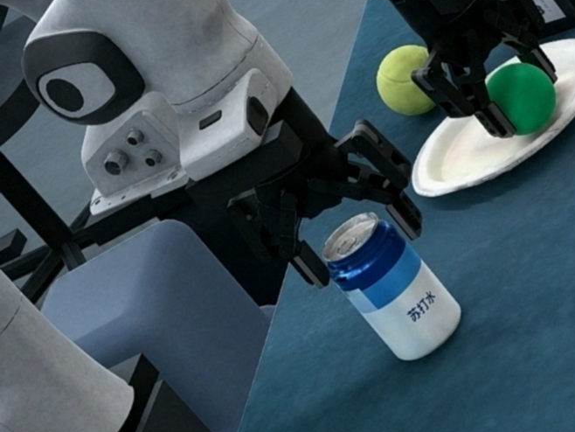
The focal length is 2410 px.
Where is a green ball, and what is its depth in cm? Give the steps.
Pixel: (523, 89)
Edges: (503, 66), (545, 124)
Size in pixels = √((545 - 503)² + (124 - 66)²) = 72 px
Physical size ≈ 6.2 cm
Distance from the camera = focal length · physical size / size in pixels = 2410 · 6.2 / 72 = 207.5 cm
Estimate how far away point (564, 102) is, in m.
2.129
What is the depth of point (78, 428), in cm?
214.3
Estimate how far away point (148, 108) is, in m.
2.510
